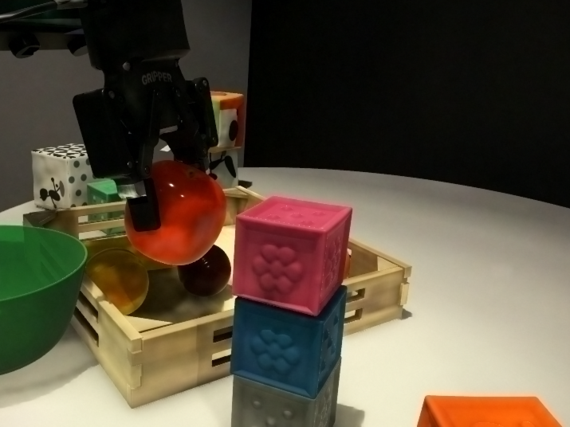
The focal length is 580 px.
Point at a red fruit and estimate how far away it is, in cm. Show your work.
Position in the image: (192, 233)
Opposite edges: (147, 256), (203, 172)
Span in the image = √((203 - 147)² + (256 - 172)²) = 101 px
Real span ≈ 7.8 cm
Distance from the camera = focal length · real span / span in the image = 580 · 7.8 / 101 = 44.8 cm
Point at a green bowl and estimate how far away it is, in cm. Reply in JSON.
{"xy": [20, 268], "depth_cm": 50.9}
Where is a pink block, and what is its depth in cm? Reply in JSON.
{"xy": [290, 268], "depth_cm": 32.7}
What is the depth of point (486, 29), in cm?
113.6
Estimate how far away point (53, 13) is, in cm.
42.5
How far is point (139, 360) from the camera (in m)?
0.400
